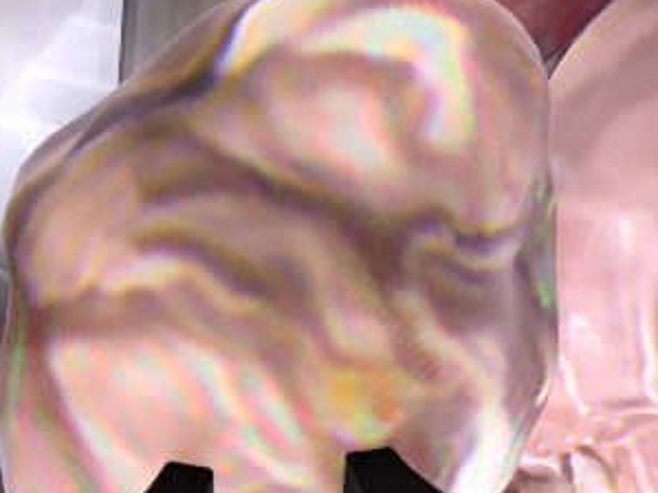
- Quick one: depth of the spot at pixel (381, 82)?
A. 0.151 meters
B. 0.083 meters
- B. 0.083 meters
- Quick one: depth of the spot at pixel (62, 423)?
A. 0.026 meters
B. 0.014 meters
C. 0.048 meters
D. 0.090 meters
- D. 0.090 meters
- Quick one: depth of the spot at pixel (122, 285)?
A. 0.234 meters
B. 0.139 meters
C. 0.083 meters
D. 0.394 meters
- C. 0.083 meters
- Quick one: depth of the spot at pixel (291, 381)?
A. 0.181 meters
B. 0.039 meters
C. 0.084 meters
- C. 0.084 meters
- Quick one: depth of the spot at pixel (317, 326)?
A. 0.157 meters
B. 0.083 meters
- B. 0.083 meters
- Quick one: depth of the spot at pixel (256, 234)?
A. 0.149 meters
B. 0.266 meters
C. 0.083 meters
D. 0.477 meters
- C. 0.083 meters
